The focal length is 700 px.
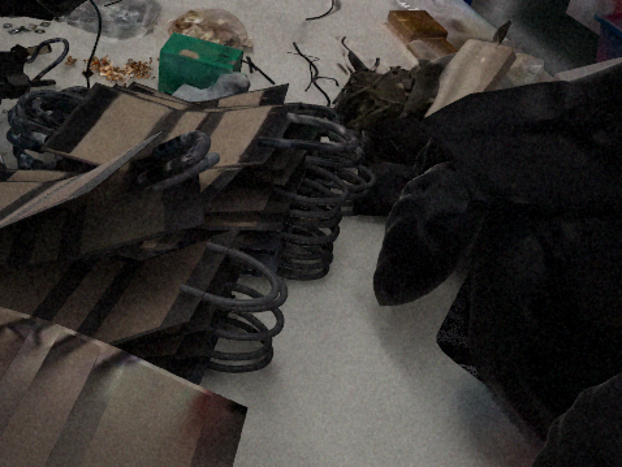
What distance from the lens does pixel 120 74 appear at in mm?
1504

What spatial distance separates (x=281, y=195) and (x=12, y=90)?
0.611m

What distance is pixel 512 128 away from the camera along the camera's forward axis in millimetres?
991

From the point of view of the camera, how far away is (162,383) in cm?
74.8

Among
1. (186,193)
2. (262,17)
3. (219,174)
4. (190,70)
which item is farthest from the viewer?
(262,17)

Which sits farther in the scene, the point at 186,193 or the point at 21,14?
the point at 21,14

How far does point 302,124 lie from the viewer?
3.520 feet

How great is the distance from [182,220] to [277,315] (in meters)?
0.192

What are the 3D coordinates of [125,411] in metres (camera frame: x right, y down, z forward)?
(-0.190, 0.182, 0.724)

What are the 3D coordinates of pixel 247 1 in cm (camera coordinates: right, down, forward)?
(-17.4, -64.1, 192.2)

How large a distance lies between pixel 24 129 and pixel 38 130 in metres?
0.065

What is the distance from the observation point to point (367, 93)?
5.384 feet

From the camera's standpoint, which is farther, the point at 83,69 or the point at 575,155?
the point at 83,69

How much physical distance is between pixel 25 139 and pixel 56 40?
1.289 feet

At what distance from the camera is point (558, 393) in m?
0.901

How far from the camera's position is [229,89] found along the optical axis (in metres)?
1.422

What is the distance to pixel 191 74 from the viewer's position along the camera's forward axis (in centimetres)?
146.8
